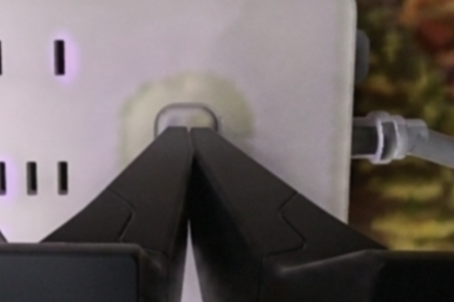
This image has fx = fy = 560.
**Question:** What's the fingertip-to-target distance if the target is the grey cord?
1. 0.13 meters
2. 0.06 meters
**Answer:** 2

